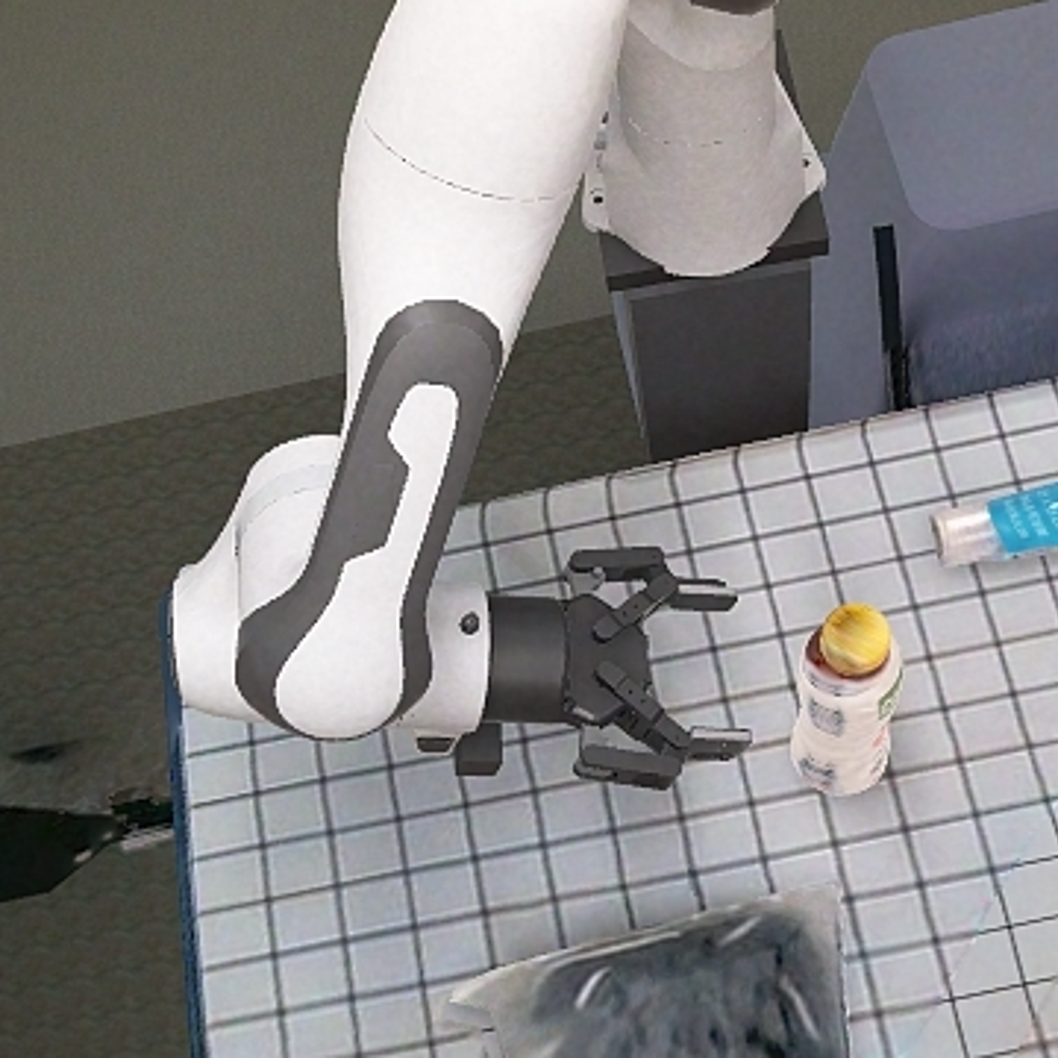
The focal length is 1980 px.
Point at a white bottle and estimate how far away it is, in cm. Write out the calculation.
Location: (821, 753)
Edge pixels: (802, 707), (890, 718)
Span in the image = sqrt((890 - 802)^2 + (718 - 707)^2) = 89 px
Actual span: about 5.3 cm
Depth = focal length * actual span / span in the image = 1980 * 5.3 / 89 = 117.9 cm
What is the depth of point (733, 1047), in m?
1.227
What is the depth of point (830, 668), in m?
1.168
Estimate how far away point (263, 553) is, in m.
1.021
